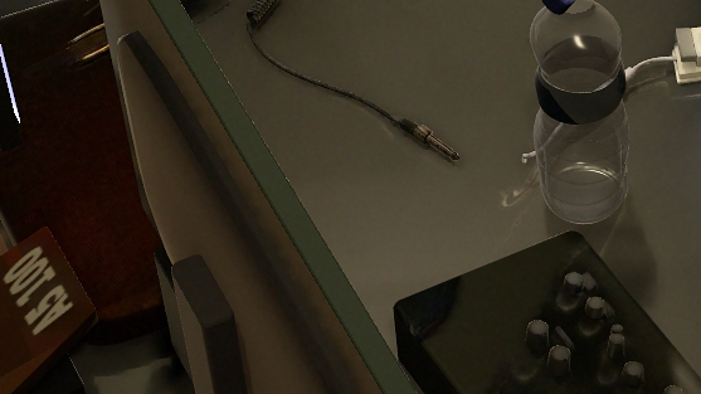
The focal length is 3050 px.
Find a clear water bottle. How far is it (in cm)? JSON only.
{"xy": [565, 132], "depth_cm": 210.3}
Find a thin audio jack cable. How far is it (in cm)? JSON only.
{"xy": [426, 136], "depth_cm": 223.3}
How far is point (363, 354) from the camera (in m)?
1.591
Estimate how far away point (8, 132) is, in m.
2.145
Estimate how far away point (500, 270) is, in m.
2.100
